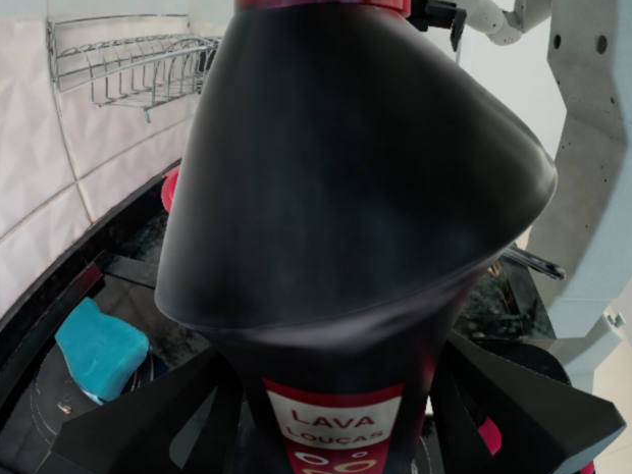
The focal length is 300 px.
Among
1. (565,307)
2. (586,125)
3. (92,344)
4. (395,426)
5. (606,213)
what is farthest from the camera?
(565,307)

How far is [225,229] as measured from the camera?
3.5 centimetres

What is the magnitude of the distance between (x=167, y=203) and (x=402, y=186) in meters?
0.310

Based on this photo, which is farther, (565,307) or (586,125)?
(565,307)

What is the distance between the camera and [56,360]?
0.212 meters

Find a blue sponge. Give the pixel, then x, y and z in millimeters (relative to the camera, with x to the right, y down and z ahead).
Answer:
[95, 352], at (-200, 104, 205)

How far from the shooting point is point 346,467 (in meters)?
0.091

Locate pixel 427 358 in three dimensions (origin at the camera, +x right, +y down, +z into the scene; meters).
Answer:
(0.024, 0.027, 0.060)

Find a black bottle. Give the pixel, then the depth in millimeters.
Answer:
[359,301], 31 millimeters

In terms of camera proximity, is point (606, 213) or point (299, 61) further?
point (606, 213)

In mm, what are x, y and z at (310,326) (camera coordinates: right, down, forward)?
(-1, 11, 34)

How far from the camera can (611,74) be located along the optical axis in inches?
6.92

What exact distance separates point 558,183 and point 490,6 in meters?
0.497

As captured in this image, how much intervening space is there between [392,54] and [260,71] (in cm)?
1.5

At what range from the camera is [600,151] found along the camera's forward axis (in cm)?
26.6

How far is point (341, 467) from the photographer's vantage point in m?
0.091

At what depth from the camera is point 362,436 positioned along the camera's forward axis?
0.073 m

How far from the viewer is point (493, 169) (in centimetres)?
2.9
